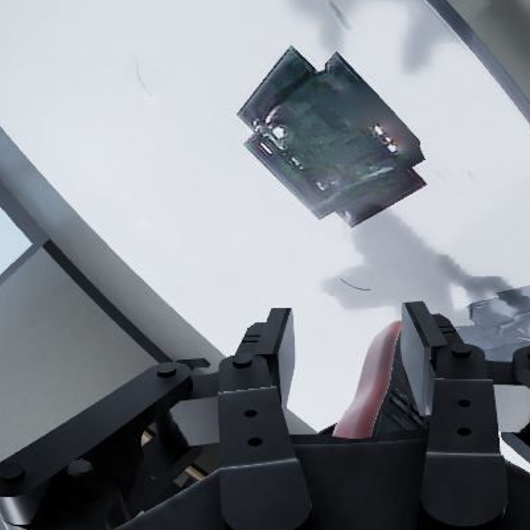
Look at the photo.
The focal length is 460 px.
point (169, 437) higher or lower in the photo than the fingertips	lower
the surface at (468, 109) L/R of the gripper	right
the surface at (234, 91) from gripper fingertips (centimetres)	26.9
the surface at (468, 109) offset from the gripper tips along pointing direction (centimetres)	14.7
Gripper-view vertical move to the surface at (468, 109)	up
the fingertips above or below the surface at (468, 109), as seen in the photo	below
